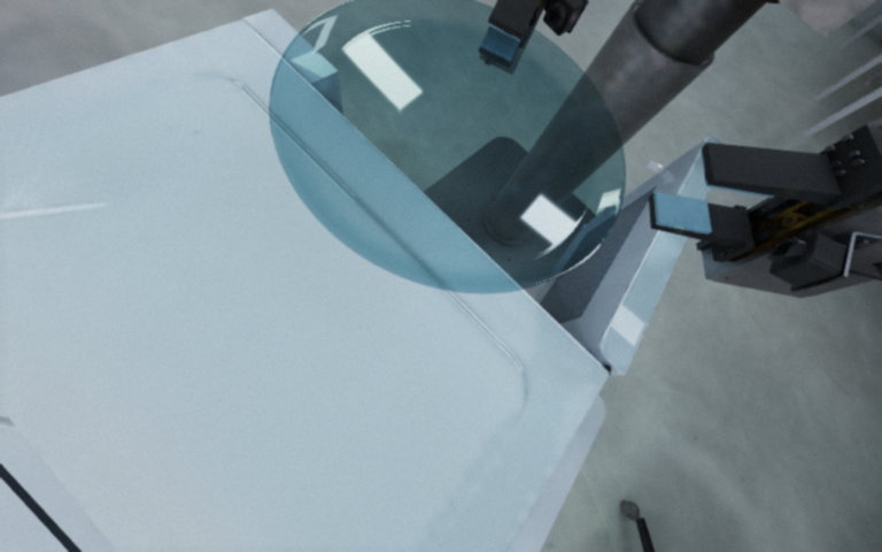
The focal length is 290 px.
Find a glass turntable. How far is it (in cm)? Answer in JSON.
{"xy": [463, 175], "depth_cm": 19.8}
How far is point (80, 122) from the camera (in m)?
0.203
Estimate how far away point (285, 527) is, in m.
0.159
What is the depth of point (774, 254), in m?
0.193
